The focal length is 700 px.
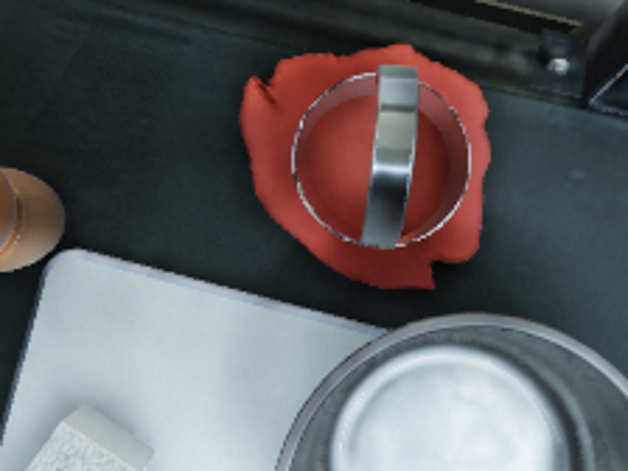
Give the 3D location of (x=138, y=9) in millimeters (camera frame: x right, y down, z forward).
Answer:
(-68, -88, 265)

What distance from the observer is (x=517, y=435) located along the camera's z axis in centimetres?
25.6

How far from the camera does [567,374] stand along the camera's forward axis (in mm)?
237

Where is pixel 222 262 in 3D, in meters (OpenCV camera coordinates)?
(-0.035, 0.010, 0.266)

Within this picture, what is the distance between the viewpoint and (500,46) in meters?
0.262

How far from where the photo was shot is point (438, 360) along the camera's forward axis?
256 mm

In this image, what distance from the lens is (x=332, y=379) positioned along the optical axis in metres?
0.205

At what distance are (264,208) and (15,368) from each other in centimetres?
11.2

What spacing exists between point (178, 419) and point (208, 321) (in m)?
0.037

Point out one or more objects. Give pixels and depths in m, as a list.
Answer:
- small metal biscuit cutter (379, 214): 0.186 m

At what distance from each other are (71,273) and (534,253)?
0.173 meters

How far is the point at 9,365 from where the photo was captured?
10.58 inches

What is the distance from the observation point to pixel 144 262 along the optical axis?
26.7 centimetres

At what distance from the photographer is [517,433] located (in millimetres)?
256

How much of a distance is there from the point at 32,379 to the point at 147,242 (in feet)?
0.212
